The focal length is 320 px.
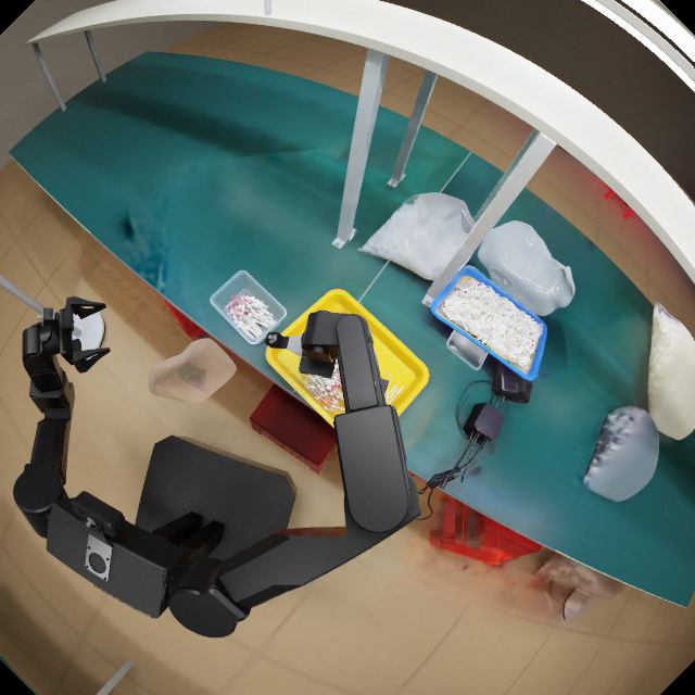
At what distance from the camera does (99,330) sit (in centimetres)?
139.3

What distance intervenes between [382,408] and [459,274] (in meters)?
0.593

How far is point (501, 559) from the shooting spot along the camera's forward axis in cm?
91.1

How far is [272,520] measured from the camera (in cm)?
106.9

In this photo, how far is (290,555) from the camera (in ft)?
1.254

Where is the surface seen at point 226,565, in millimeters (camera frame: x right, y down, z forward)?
(-190, 342, 400)

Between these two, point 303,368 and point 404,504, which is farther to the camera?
point 303,368

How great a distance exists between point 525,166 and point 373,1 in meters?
0.610

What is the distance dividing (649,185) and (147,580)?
1105 millimetres

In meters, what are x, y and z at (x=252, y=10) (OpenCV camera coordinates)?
(-0.193, -0.686, 0.373)

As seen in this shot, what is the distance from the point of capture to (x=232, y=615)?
354 mm

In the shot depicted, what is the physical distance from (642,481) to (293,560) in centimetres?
122.6

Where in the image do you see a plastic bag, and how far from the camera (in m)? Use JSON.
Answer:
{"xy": [512, 272], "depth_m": 0.818}

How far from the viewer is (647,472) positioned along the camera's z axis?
2.465ft

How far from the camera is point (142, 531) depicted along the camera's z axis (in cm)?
45.8

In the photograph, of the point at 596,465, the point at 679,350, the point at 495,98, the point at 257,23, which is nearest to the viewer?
the point at 495,98

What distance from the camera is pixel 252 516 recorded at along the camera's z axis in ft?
3.492

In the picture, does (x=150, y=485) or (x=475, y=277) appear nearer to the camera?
(x=475, y=277)

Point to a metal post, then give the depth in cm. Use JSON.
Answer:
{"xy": [375, 86], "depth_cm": 43.2}
